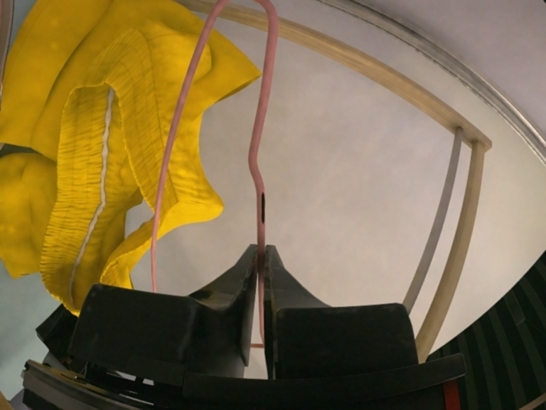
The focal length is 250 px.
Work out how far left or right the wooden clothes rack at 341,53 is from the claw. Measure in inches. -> Right: 3.3 inches.
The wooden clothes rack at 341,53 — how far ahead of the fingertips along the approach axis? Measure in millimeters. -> 220 millimeters.
